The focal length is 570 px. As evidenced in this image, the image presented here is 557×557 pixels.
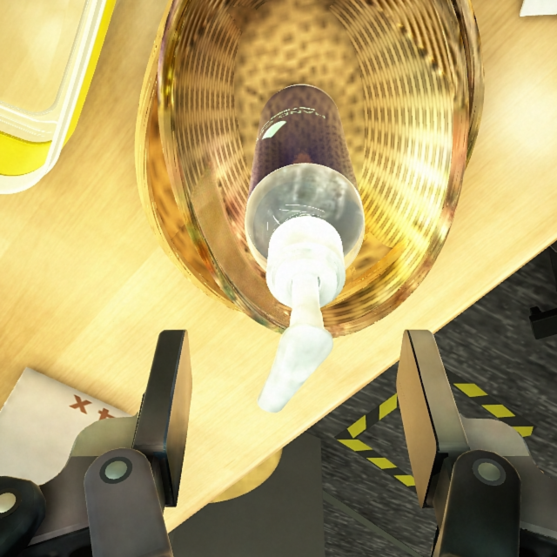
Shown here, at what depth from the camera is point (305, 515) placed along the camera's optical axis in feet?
5.368

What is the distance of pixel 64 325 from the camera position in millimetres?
440

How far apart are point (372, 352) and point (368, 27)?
9.64 inches

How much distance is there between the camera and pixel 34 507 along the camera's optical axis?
0.097 m

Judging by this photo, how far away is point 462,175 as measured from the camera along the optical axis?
0.296m

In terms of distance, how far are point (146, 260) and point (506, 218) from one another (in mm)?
251

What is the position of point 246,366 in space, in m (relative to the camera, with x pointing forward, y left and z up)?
(0.459, 0.026, -0.072)

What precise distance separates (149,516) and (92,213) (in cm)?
32.2

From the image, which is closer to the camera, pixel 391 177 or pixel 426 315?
pixel 391 177

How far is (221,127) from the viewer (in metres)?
0.313

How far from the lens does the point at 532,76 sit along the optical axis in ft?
1.087

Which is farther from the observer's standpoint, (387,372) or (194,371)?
(387,372)

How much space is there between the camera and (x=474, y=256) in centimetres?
39.8

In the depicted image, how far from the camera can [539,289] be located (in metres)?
1.575

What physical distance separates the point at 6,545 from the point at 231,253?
0.238 m

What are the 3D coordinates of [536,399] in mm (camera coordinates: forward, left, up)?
(1806, -825, -388)

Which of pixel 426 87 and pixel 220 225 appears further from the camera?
pixel 220 225
